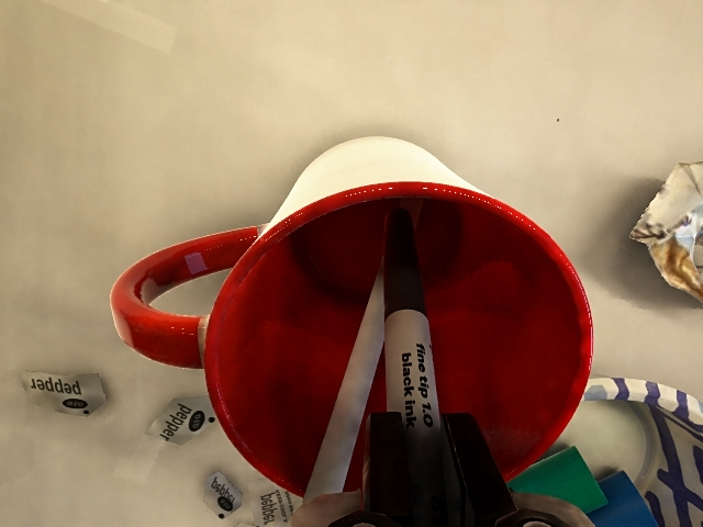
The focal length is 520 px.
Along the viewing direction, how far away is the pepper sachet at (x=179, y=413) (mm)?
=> 255 millimeters
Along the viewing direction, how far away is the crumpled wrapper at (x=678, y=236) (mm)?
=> 190 millimeters
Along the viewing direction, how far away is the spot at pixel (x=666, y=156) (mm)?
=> 214 millimeters
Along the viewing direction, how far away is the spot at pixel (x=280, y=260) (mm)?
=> 191 millimeters
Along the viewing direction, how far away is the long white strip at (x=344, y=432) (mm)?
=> 138 millimeters
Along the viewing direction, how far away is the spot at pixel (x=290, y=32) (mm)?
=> 197 millimeters
